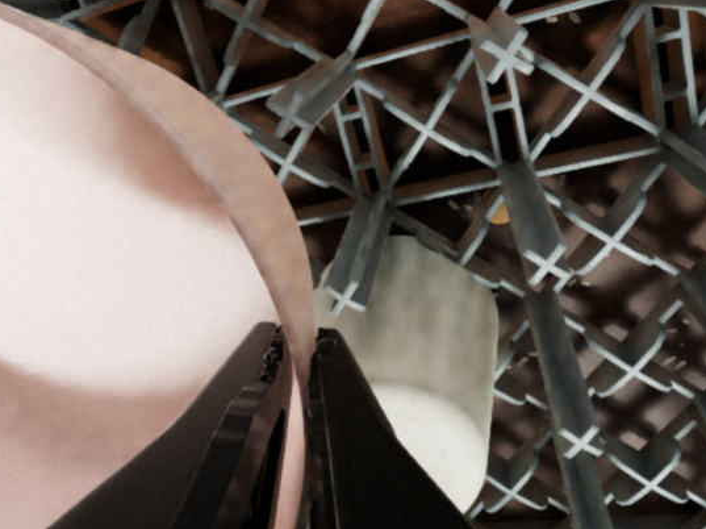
In this image, the depth of the surface at 205,11 is roughly 23.2 cm.
Relative to the camera, the surface at 225,369 sits at a depth of 7.7 cm.
The depth of the surface at 83,223 is 12.8 cm.
From the lens, the surface at 404,387 is about 17.1 cm away.
Measured in 3D, the distance from the surface at 66,484 to the surface at 40,269 is 5.1 cm.
The distance from the surface at 404,387 to the surface at 58,346 is 8.9 cm.
In camera coordinates, the surface at 40,269 has a depth of 13.4 cm.
